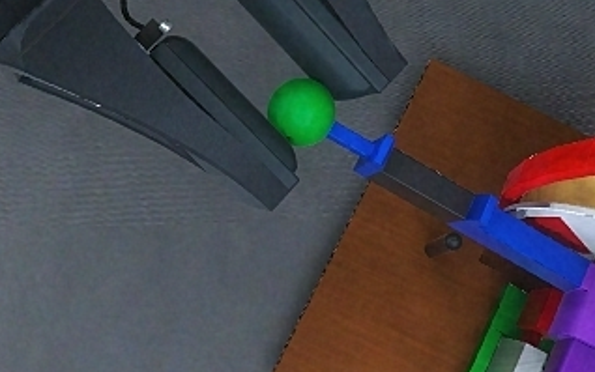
Input: The axle located at (575, 363) or the surface at (199, 81), which one's closer? Answer in a sentence.
Output: When the surface at (199, 81) and the axle located at (575, 363) are compared by distance to the camera, the closer is the surface at (199, 81).
Input: Determine whether the surface at (435, 199) or the surface at (212, 45) is closer to the camera. Answer in a sentence.
Output: The nearer to the camera, of the surface at (435, 199) and the surface at (212, 45), is the surface at (435, 199).
Input: camera to the surface at (77, 268) distance pls
Answer in a sentence.
Output: Looking through the camera, the surface at (77, 268) is about 263 millimetres away.
